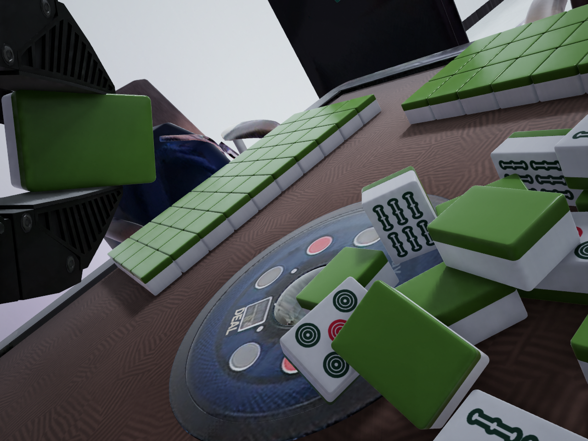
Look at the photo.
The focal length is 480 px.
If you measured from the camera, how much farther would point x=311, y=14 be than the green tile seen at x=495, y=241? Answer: Just about 116.4 centimetres.
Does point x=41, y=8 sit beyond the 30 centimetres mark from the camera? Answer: No
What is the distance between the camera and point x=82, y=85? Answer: Its depth is about 16.6 centimetres.
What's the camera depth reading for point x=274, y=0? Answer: Maybe 136.9 centimetres.
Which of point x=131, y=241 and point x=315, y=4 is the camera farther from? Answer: It would be point x=315, y=4.
